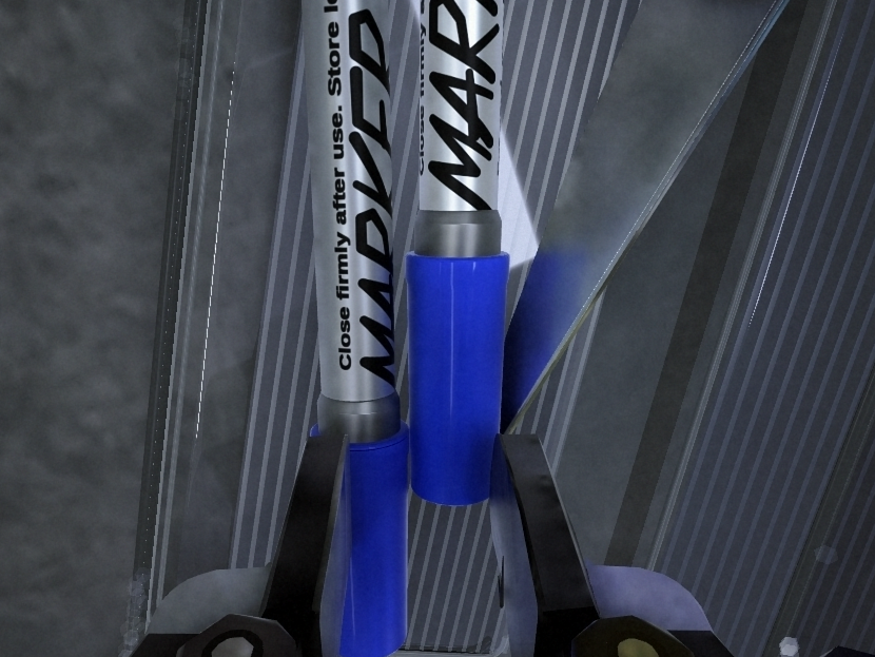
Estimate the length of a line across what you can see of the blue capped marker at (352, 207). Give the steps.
Physical size ≈ 1.2 cm
Edge pixels: (312, 209), (391, 207)
Size in the image = √((391 − 312)² + (209 − 207)²) = 79 px
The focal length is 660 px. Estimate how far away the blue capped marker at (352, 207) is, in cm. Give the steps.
Distance from the camera = focal length × physical size ÷ size in the image = 660 × 1.2 ÷ 79 = 10.0 cm
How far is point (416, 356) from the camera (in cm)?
10.9
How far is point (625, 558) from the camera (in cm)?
15.5
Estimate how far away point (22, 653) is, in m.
0.139
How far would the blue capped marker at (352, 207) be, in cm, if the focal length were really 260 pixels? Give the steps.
Distance from the camera = focal length × physical size ÷ size in the image = 260 × 1.2 ÷ 79 = 3.9 cm
